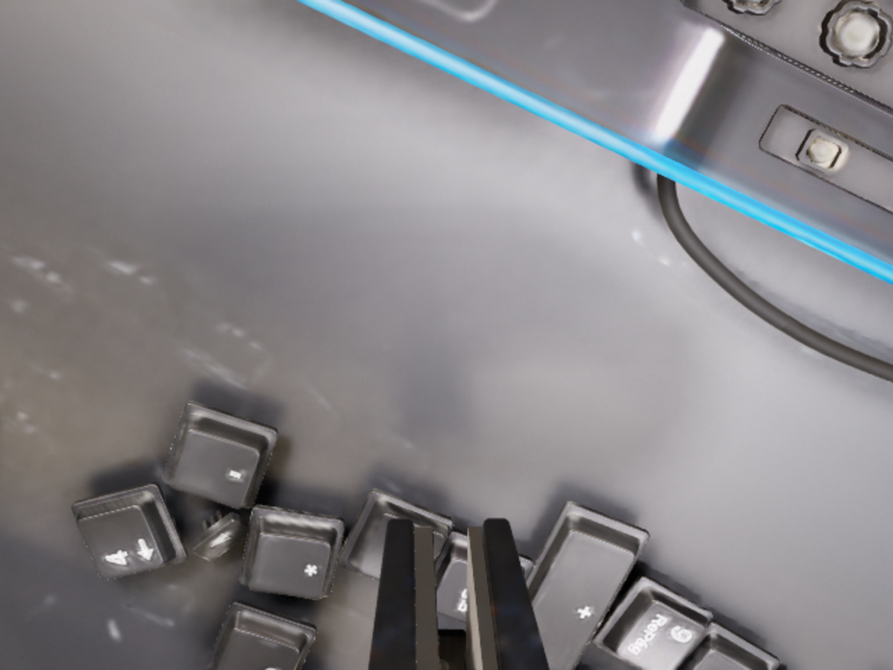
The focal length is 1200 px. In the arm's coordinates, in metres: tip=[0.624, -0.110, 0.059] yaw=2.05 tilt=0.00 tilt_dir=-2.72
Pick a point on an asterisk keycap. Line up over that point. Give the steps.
Asterisk keycap: at (307, 570)
Where the gripper would land: (439, 481)
Offset right in the image ≈ -0.025 m
Offset up in the image ≈ -0.014 m
Image right, in the arm's axes = (cos(yaw), sin(yaw)) = (cos(2.05), sin(2.05)) = (-0.461, 0.887)
Image up, in the arm's axes = (-sin(yaw), cos(yaw)) = (-0.887, -0.461)
Move = offset right · image right + offset up · image up = -0.025 · (-0.461, 0.887) + (-0.014) · (-0.887, -0.461) = (0.024, -0.016) m
Goal = tip + move = (0.624, -0.110) + (0.024, -0.016) = (0.648, -0.126) m
Length of the move = √(0.024² + (-0.016)²) = 0.029 m
Lined up before moving (within 0.02 m)? 0.029 ≥ 0.02, so no
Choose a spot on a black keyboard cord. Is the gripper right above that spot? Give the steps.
Black keyboard cord: at (677, 221)
Where the gripper would land: (439, 481)
Offset right in the image ≈ 0.039 m
Offset up in the image ≈ 0.056 m
Image right, in the arm's axes = (cos(yaw), sin(yaw)) = (cos(2.05), sin(2.05)) = (-0.461, 0.887)
Image up, in the arm's axes = (-sin(yaw), cos(yaw)) = (-0.887, -0.461)
Move = offset right · image right + offset up · image up = 0.039 · (-0.461, 0.887) + 0.056 · (-0.887, -0.461) = (-0.068, 0.009) m
Goal = tip + move = (0.624, -0.110) + (-0.068, 0.009) = (0.556, -0.101) m
Length of the move = √((-0.068)² + 0.009²) = 0.069 m
Lined up (within 0.02 m)? 0.069 ≥ 0.02, so no
